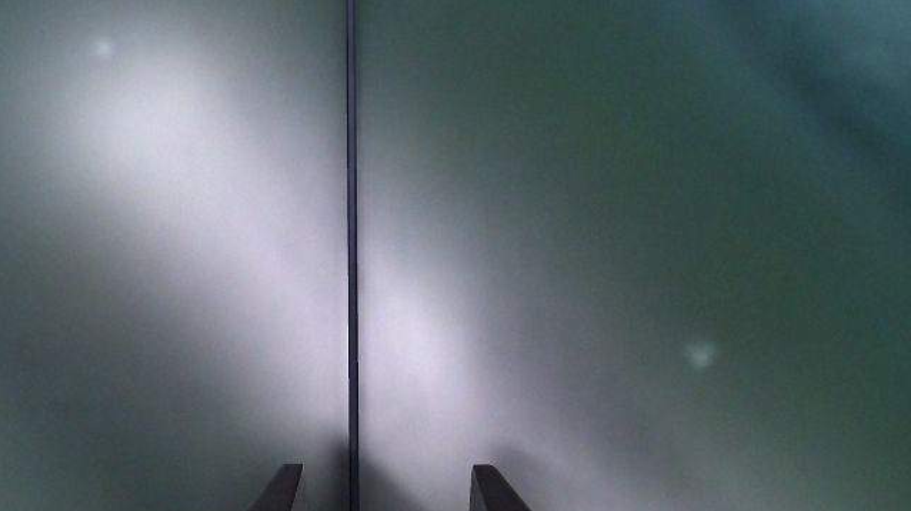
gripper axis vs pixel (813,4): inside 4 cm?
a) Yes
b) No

b

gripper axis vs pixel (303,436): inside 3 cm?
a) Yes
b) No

a

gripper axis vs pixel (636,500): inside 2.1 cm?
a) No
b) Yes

a

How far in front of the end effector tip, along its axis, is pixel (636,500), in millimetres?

12 mm

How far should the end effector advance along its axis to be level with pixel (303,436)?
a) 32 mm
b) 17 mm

b

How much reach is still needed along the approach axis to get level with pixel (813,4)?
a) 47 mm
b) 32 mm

a

